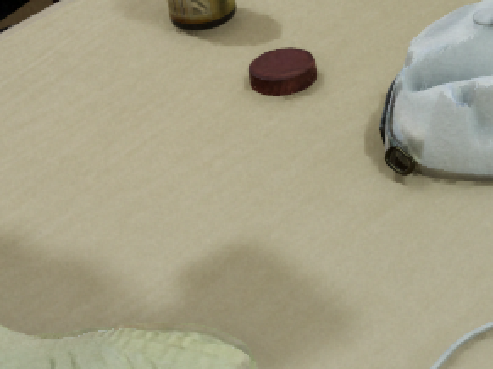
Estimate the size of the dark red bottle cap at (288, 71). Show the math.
Physical size ≈ 4.0 cm
Opposite edges: (249, 71), (316, 71)
Size in the image = 316 - 249 = 67 px
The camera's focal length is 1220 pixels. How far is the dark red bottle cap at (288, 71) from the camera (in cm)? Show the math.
Distance = focal length * physical size / size in the image = 1220 * 4.0 / 67 = 72.8 cm
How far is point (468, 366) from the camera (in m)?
0.511
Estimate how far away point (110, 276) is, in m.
0.607
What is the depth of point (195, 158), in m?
0.682
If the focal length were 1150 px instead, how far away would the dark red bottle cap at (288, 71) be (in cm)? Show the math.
Distance = focal length * physical size / size in the image = 1150 * 4.0 / 67 = 68.7 cm
